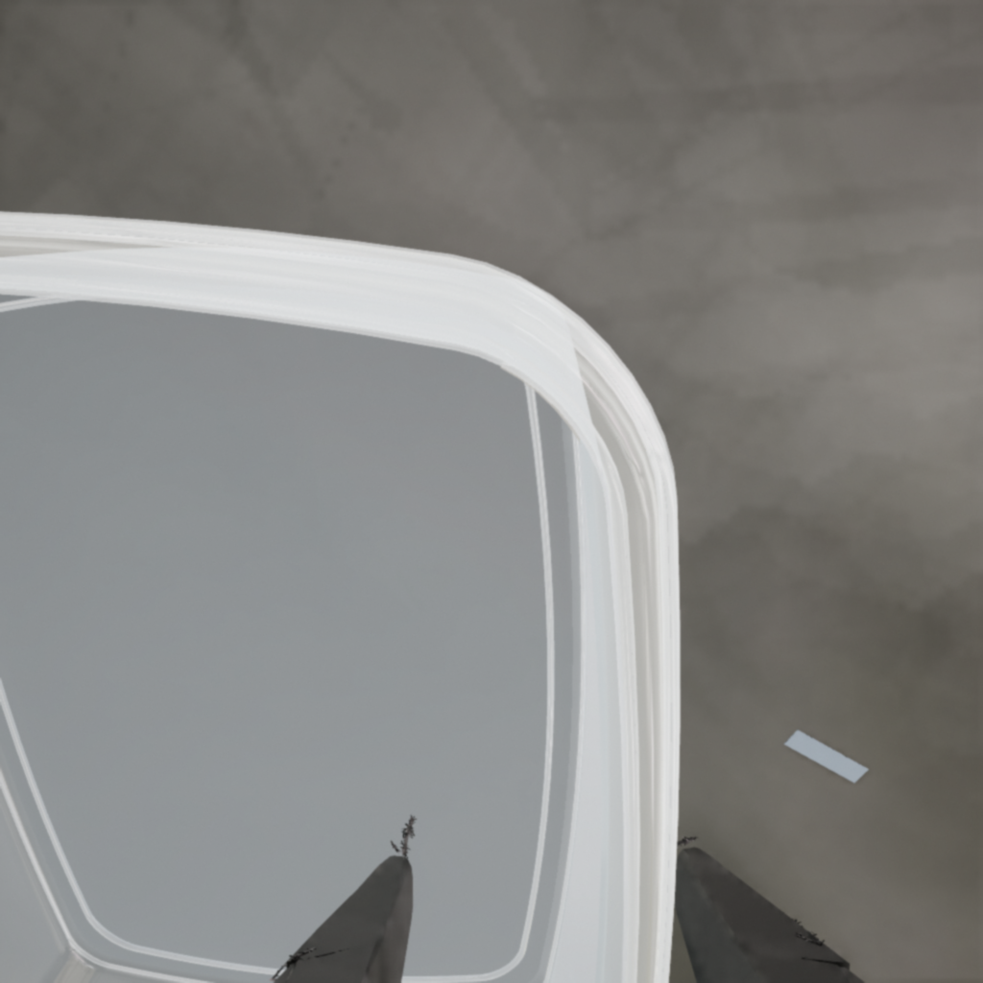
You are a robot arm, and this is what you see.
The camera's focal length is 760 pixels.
To be in line with the surface at (225, 11), the fingertips should slide 2.0 in left.
In the end effector's own frame, reaching the surface at (832, 698) takes a move of 2.4 in right, 0.1 in up and 1.6 in forward.
In camera coordinates, the surface at (225, 11) has a depth of 4.7 in.
The alignment correction needed for the surface at (860, 181) in the tool frame is 2.0 in right and 4.0 in up.
The along-axis distance from the fingertips to the surface at (860, 181) works out to 1.7 in.
